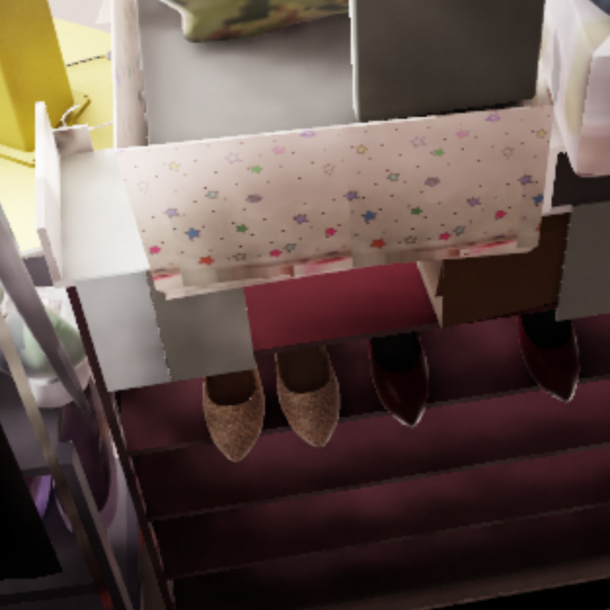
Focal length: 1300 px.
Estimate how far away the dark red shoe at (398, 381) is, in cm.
153.6
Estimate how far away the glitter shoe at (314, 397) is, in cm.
152.0
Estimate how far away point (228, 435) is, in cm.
149.7
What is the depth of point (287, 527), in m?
1.805
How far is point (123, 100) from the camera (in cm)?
116.5
